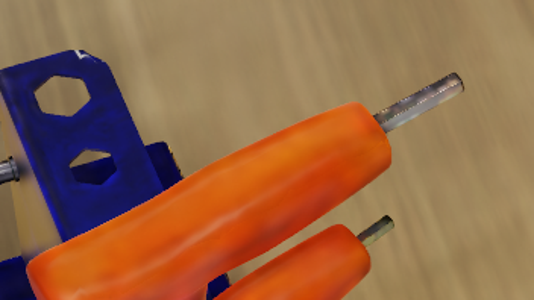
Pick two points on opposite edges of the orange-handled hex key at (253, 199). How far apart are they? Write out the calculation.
Actual span ~ 2.0 cm
Edge pixels: (230, 154), (278, 245)
Span in pixels = sqrt((278 - 230)**2 + (245 - 154)**2) = 103 px
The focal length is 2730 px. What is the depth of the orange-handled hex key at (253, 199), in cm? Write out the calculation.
Distance from the camera = focal length * actual span / span in pixels = 2730 * 2.0 / 103 = 53.0 cm
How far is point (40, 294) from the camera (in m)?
0.51
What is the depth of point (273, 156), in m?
0.52
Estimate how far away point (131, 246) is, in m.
0.51
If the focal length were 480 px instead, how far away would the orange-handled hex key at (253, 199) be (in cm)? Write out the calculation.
Distance from the camera = focal length * actual span / span in pixels = 480 * 2.0 / 103 = 9.3 cm
